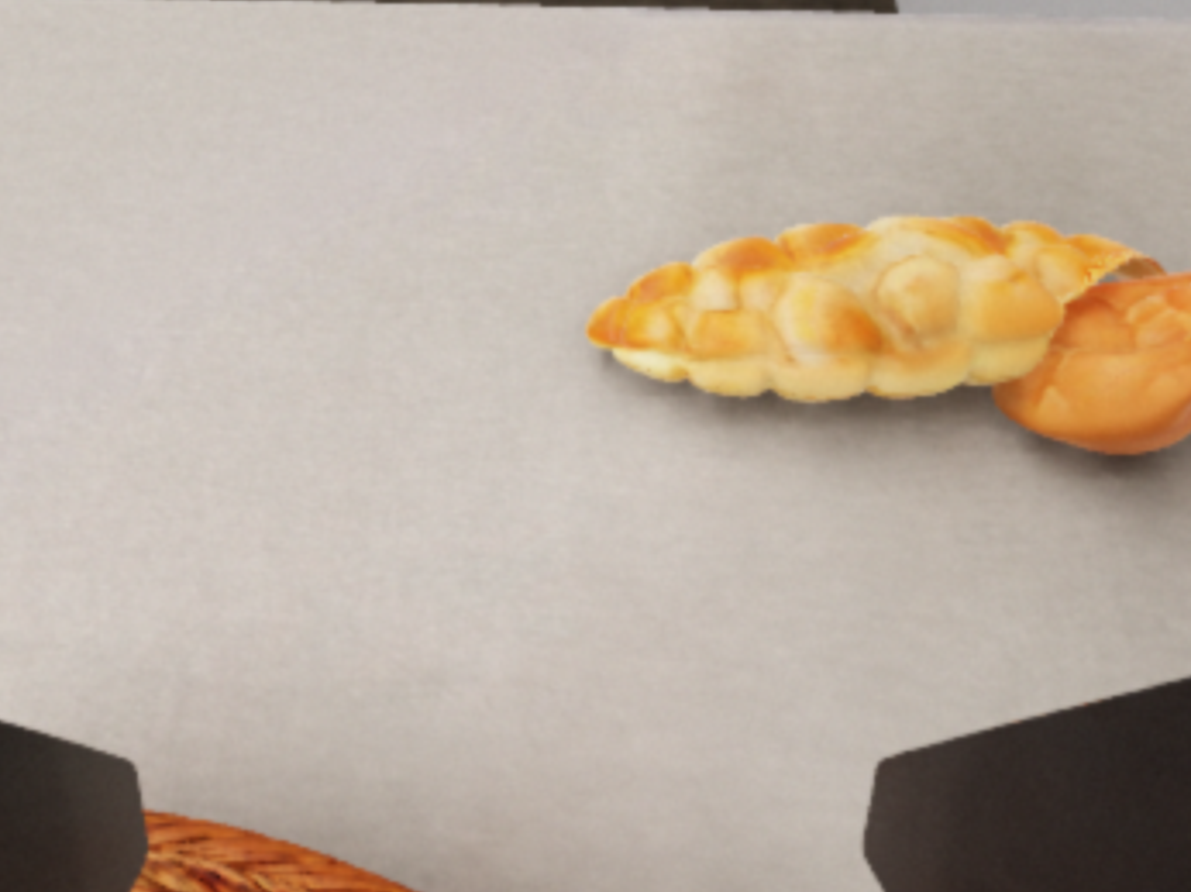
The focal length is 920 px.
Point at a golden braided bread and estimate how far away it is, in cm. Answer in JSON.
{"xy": [748, 339], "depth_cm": 30.4}
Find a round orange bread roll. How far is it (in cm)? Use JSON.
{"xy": [1113, 335], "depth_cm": 30.4}
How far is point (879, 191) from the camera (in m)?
0.378
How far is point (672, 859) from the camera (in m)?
0.260
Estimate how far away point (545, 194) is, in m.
0.376
